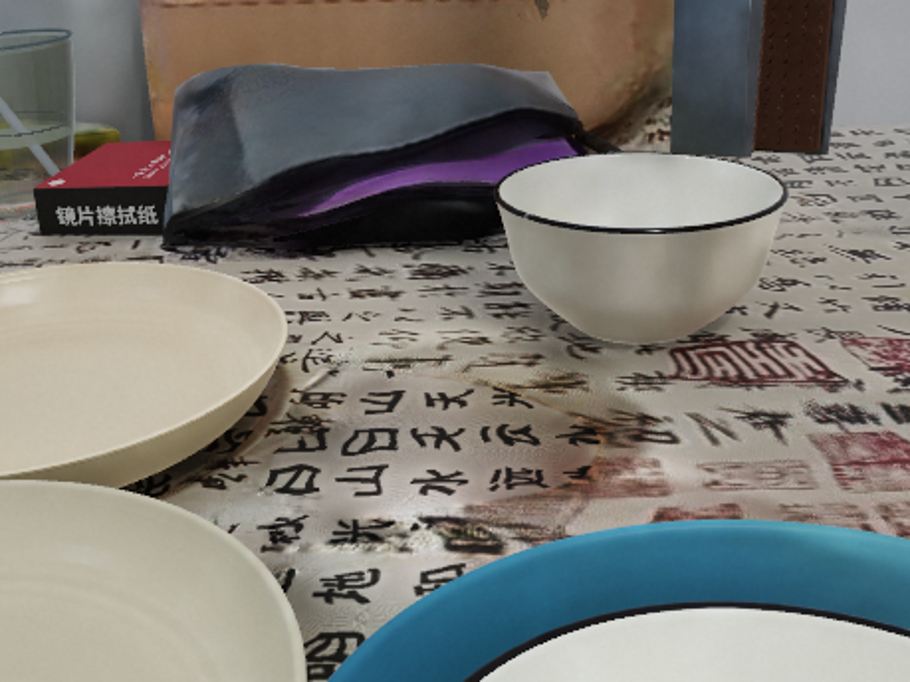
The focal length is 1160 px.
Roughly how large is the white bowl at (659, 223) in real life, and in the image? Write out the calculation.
Actual size ≈ 9.9 cm
Edges: (510, 247), (771, 247)
Apparent size = 771 − 510 = 261 px
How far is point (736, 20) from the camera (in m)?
0.30
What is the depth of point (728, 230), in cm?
42.5
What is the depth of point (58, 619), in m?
0.31
